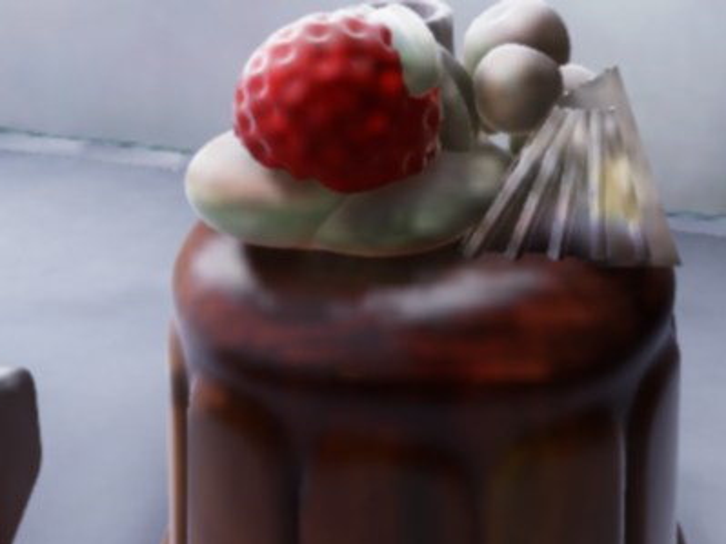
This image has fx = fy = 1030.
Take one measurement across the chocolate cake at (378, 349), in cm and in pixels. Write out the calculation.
Physical span: about 5.0 cm
Opposite edges: (166, 349), (680, 349)
Span in the image = 680 - 166 = 514 px
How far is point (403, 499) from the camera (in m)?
0.087
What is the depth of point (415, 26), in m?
0.089
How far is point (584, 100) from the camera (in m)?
0.094
